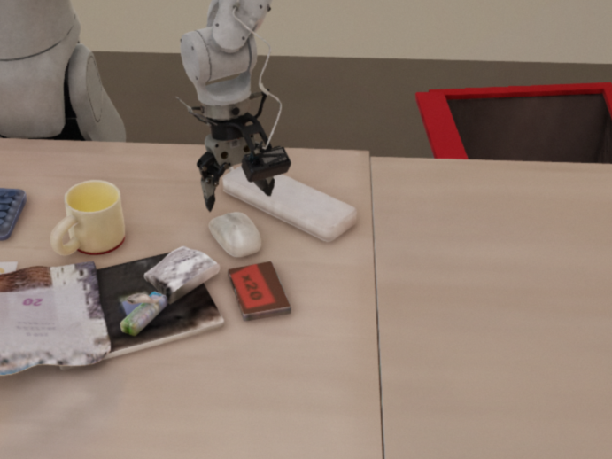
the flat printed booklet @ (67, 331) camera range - 1.55m
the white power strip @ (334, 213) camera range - 1.78m
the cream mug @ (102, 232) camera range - 1.70m
